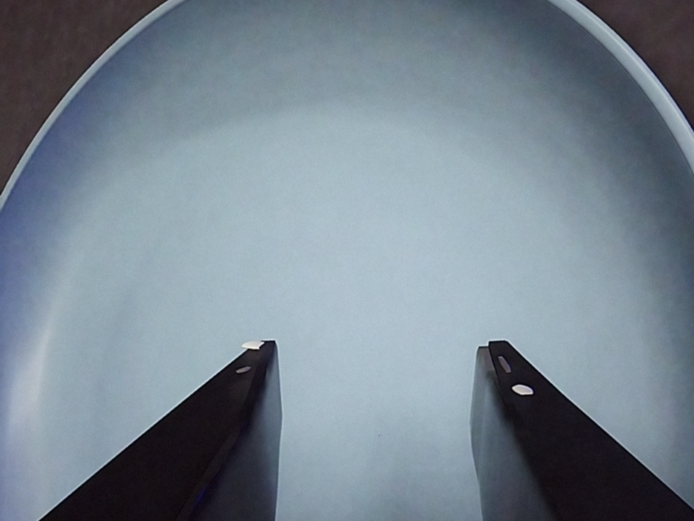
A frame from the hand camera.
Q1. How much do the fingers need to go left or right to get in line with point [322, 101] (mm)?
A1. 13 millimeters left, roughly.

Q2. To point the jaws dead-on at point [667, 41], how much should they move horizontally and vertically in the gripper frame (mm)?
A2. Move 57 millimeters right and 17 millimeters up to align with point [667, 41].

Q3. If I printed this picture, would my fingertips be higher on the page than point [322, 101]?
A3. No.

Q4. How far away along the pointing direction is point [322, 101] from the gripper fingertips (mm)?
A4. I'd say 120 millimeters.

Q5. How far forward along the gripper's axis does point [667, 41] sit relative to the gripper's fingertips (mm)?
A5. Point [667, 41] is 89 millimeters ahead.

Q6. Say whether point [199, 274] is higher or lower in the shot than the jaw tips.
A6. In the shot, point [199, 274] appears higher than the jaw tips.

